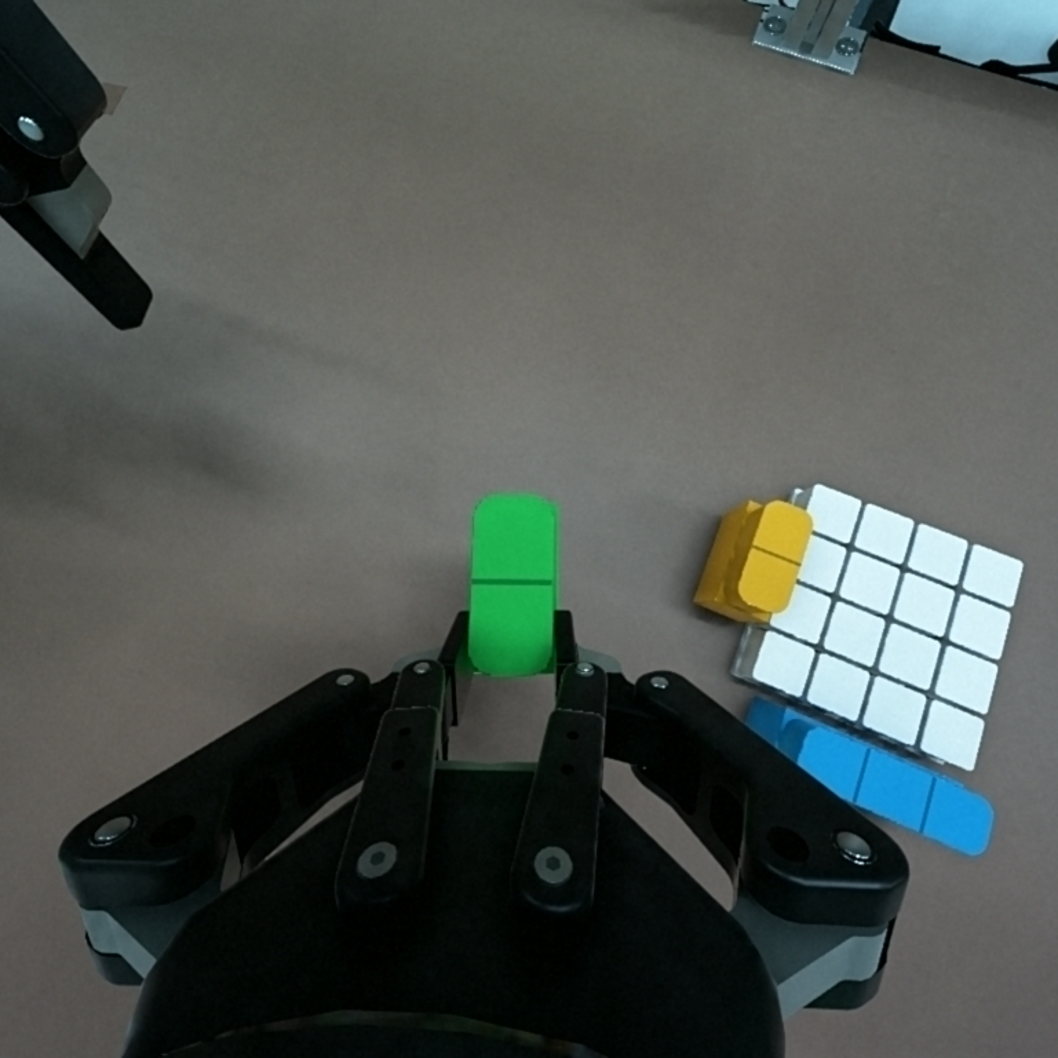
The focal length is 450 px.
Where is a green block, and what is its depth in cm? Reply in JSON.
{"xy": [528, 557], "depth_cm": 14.8}
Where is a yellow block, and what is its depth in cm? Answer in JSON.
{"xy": [744, 568], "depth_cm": 23.6}
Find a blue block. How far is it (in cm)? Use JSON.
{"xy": [912, 795], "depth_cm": 21.4}
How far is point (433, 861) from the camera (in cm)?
7.1
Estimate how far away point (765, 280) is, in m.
0.330
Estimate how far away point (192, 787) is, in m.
0.082
